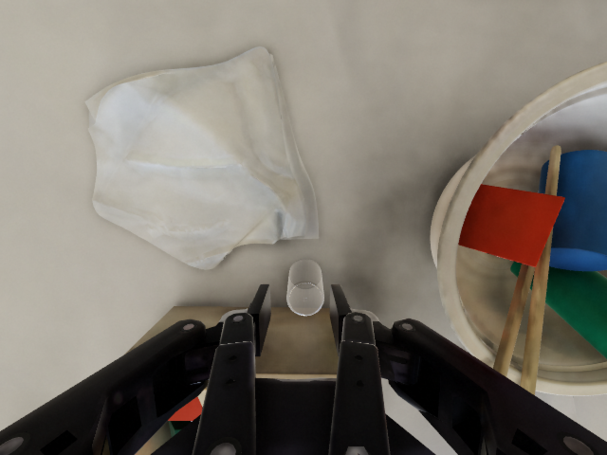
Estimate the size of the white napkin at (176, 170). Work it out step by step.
Actual span ≈ 13.6 cm
Endpoints: (92, 195), (293, 137)
Span in the image = √((293 − 92)² + (195 − 137)²) = 209 px
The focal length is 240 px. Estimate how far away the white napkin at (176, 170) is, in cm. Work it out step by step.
Depth = focal length × actual span / span in the image = 240 × 13.6 / 209 = 15.6 cm
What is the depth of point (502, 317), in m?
0.152
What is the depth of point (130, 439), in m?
0.070
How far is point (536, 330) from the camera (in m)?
0.114
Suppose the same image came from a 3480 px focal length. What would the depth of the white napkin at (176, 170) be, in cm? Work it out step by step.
Depth = focal length × actual span / span in the image = 3480 × 13.6 / 209 = 226.4 cm
